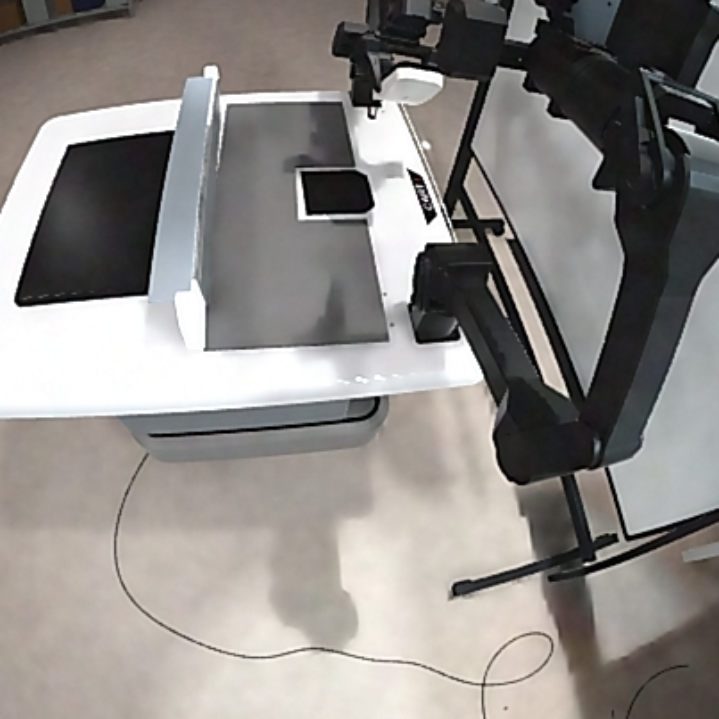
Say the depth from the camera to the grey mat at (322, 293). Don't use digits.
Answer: Sixty-three centimetres
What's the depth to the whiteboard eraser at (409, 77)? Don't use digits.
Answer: Forty-six centimetres
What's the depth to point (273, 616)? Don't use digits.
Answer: One hundred six centimetres
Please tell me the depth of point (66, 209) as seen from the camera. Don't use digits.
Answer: Sixty-three centimetres
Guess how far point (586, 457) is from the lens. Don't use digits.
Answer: Twenty-nine centimetres
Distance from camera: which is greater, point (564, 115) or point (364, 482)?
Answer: Point (364, 482)
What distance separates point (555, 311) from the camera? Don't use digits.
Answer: One hundred two centimetres
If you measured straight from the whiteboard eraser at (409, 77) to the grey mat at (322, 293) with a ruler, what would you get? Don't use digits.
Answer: Thirty-one centimetres
